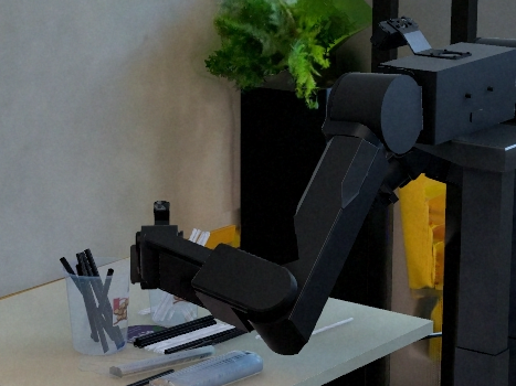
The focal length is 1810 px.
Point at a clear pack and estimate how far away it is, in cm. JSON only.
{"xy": [138, 362], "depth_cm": 336.8}
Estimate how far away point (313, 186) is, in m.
2.694
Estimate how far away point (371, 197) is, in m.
2.714
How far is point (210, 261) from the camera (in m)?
2.667
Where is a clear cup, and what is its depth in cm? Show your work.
Position in the image: (109, 298)
Opposite edges: (68, 306), (129, 306)
Apparent size = 129 - 68 = 61 px
True size ~ 11.5 cm
Distance = focal length * true size / apparent size = 1810 * 11.5 / 61 = 341.2 cm
